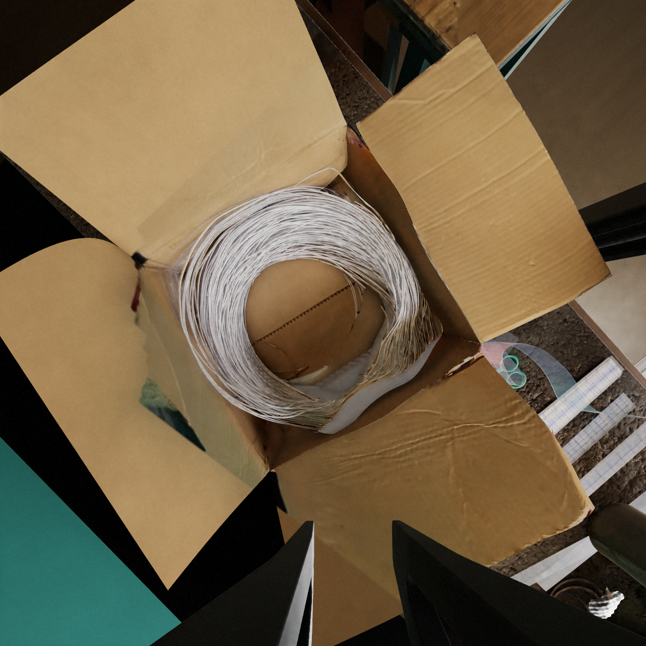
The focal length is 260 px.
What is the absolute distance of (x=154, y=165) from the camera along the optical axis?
276 millimetres

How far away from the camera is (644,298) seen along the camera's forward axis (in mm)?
1241

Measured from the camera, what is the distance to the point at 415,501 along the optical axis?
258mm

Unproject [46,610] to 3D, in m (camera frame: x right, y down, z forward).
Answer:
(-0.539, 0.561, 0.505)

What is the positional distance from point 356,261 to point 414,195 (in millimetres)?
112

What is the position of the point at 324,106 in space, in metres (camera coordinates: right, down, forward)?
(0.001, -0.231, 0.276)

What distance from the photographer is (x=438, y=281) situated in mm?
307

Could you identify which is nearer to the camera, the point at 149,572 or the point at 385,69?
the point at 149,572

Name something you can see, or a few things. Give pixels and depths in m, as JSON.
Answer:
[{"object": "white wire coil", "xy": [242, 258], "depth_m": 0.363}, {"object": "blue lined strip", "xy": [594, 482], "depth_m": 0.391}]

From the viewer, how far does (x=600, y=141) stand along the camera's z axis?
121.8 cm

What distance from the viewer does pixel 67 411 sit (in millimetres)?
233

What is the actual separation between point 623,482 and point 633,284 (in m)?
1.402

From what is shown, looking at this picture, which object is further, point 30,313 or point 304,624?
point 30,313

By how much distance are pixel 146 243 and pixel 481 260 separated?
0.383 meters

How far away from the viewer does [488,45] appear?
0.581m

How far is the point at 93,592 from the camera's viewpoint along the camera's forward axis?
1.864ft

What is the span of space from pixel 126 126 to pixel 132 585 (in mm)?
945

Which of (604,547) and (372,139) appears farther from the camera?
(604,547)
